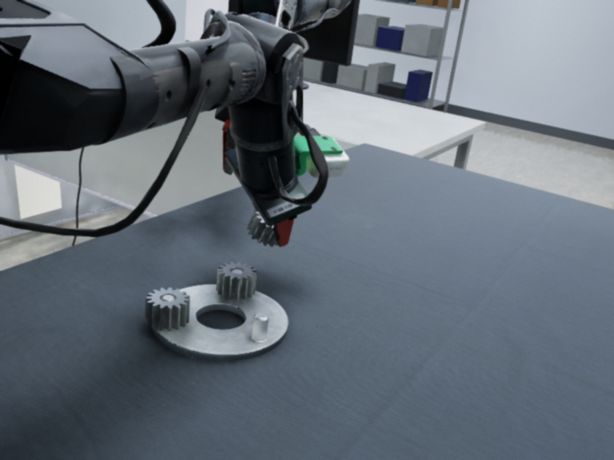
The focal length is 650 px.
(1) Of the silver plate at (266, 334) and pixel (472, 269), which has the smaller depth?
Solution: silver plate at (266, 334)
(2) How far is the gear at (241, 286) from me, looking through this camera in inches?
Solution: 27.0
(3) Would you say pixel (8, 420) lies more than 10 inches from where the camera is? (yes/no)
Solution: Yes
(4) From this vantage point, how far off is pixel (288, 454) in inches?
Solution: 19.4
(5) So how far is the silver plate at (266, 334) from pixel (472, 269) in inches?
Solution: 13.8
